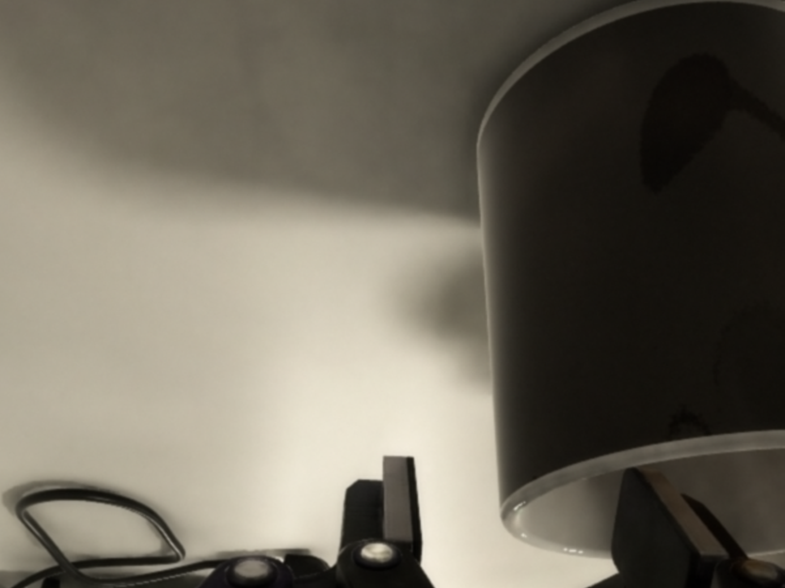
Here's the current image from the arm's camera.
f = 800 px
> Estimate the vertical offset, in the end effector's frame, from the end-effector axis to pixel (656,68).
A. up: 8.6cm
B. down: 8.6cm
A
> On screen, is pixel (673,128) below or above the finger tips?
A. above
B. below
A
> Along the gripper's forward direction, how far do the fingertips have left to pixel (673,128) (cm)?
0.8cm
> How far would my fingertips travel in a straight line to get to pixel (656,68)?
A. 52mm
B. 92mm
B
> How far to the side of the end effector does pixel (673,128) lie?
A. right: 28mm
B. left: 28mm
A
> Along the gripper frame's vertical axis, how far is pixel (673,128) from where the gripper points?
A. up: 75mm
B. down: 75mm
A
